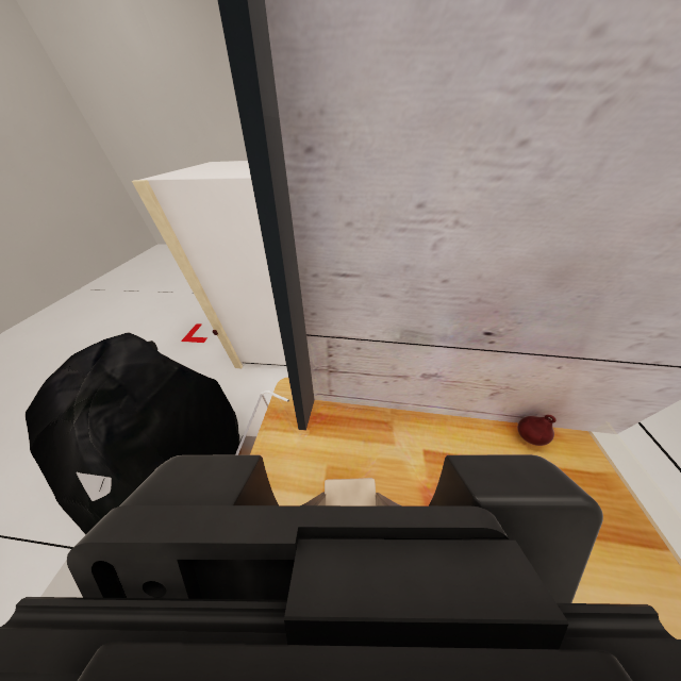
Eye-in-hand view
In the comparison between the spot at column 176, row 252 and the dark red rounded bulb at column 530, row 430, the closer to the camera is the dark red rounded bulb at column 530, row 430.
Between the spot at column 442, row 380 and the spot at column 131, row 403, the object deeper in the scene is the spot at column 131, row 403.
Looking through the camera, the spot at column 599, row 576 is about 190mm away.
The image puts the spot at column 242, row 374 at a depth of 1316mm.
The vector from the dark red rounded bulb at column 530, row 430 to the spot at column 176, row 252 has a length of 1123mm.
